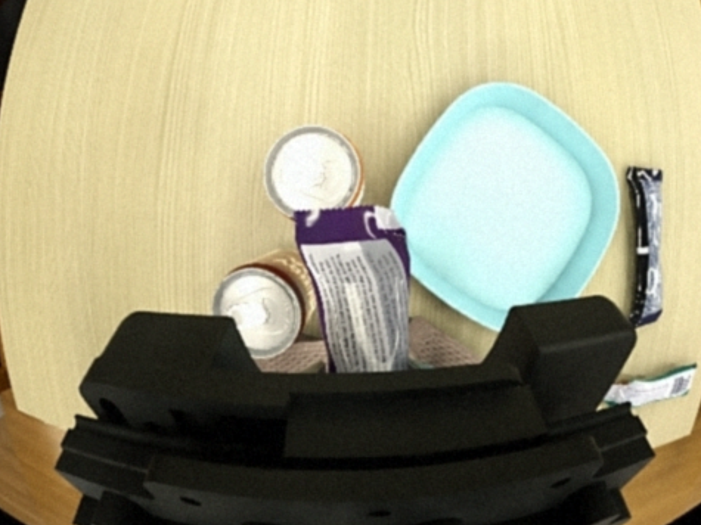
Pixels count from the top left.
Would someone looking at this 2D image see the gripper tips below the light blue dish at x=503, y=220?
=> yes
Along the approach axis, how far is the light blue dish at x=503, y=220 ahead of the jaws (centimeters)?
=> 15.6
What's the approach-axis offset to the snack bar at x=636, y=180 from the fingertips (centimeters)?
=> 16.3
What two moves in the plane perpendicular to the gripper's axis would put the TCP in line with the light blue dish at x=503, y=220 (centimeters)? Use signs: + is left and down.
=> [-12.4, 1.3]
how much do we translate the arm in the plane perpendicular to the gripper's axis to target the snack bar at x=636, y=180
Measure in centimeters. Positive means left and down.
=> [-26.9, -2.2]
